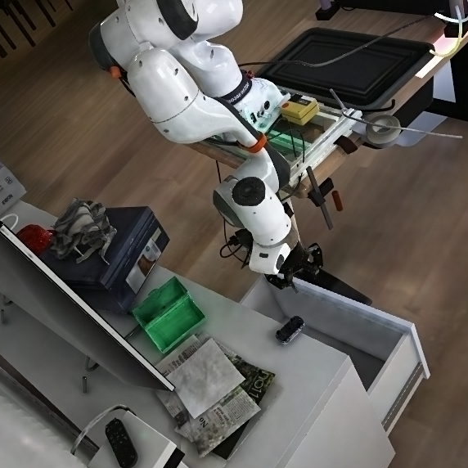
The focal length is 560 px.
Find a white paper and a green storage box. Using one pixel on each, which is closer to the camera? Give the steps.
White paper: at (221, 377), depth ≈ 119.3 cm
Green storage box: at (162, 319), depth ≈ 136.3 cm
Compare the depths: 119.3 < 136.3
Closer to the camera: white paper
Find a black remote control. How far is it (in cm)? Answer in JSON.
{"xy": [123, 445], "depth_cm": 107.5}
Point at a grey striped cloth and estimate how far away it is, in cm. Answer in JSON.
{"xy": [82, 211], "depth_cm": 148.1}
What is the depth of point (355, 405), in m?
1.22
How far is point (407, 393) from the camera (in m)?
1.46
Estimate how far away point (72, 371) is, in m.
1.44
